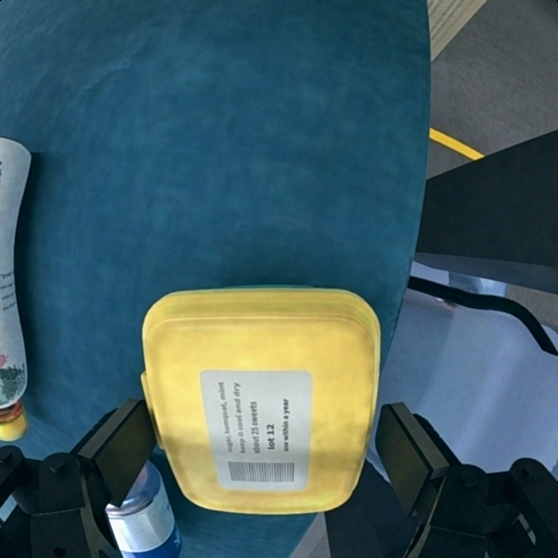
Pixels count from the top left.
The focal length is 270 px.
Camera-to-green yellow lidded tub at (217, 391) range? 68 mm
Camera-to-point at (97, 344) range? 143 mm
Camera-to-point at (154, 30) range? 116 mm
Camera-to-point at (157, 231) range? 134 mm
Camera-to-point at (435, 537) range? 25 mm
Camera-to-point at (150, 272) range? 137 mm
